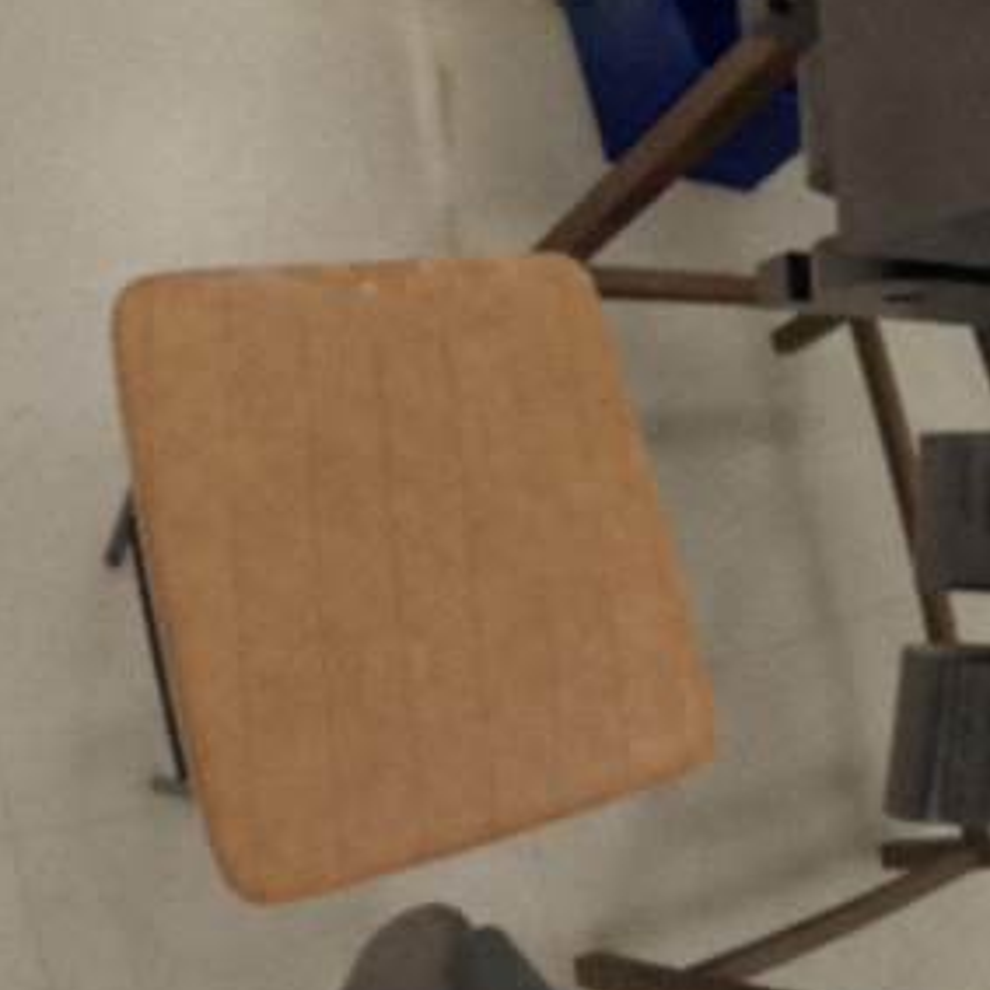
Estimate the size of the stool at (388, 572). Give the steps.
True size: about 34.9 cm
Endpoints: (311, 262), (459, 853)
Apparent size = sqrt((459 - 311)^2 + (853 - 262)^2) = 609 px
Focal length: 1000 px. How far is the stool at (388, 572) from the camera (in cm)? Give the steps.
Depth = focal length * true size / apparent size = 1000 * 34.9 / 609 = 57.3 cm
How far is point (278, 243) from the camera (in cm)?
129.9
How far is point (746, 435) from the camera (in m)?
1.50
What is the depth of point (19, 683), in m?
1.00
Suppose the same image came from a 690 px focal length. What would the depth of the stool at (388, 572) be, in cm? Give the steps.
Depth = focal length * true size / apparent size = 690 * 34.9 / 609 = 39.5 cm
